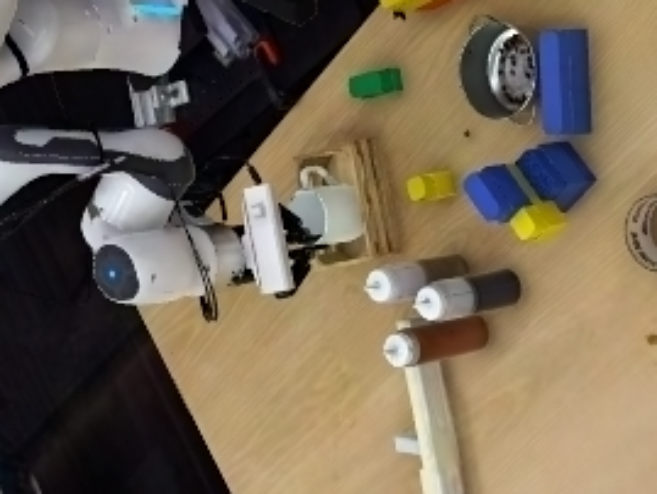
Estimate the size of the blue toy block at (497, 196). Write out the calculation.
Actual span ≈ 6.5 cm
Edges: (480, 171), (512, 217)
Span in pixels = √((512 − 480)² + (217 − 171)²) = 56 px
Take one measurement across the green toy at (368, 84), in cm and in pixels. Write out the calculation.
Actual span ≈ 7.0 cm
Edges: (349, 88), (400, 79)
Span in pixels = √((400 − 349)² + (88 − 79)²) = 52 px
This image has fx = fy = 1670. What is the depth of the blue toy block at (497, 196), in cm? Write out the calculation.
Distance from the camera = focal length × actual span ÷ span in pixels = 1670 × 6.5 ÷ 56 = 193.8 cm
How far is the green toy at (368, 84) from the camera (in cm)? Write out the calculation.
Distance from the camera = focal length × actual span ÷ span in pixels = 1670 × 7.0 ÷ 52 = 224.8 cm
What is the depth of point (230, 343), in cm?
249.2
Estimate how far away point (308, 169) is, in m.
2.247
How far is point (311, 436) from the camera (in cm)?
237.8
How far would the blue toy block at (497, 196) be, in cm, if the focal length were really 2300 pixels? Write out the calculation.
Distance from the camera = focal length × actual span ÷ span in pixels = 2300 × 6.5 ÷ 56 = 267.0 cm
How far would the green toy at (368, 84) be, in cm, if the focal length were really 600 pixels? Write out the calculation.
Distance from the camera = focal length × actual span ÷ span in pixels = 600 × 7.0 ÷ 52 = 80.8 cm
